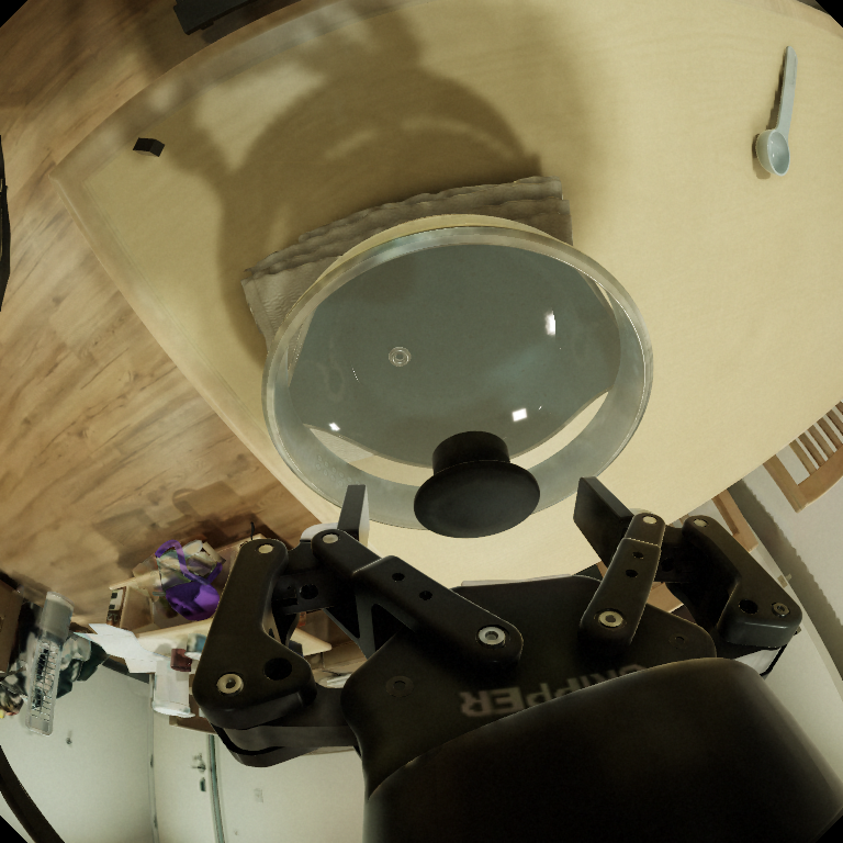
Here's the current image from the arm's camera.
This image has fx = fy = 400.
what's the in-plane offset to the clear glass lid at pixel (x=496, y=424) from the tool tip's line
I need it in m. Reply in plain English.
The sideways and vertical offset from the gripper's axis to the clear glass lid is 0.012 metres right and 0.026 metres up.
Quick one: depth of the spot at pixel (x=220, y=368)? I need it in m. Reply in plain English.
From the lens, the spot at pixel (x=220, y=368) is about 0.242 metres away.
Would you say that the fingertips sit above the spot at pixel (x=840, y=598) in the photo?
Yes.
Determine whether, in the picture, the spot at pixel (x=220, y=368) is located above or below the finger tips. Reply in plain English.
In the picture, the spot at pixel (x=220, y=368) is above the finger tips.
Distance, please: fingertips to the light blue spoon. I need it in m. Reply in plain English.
The light blue spoon is located 0.395 metres from the end effector's fingertips.
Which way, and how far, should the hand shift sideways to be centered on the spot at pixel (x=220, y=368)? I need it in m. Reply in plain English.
The arm's lateral step to align the jaws with the spot at pixel (x=220, y=368) is 0.153 metres left.
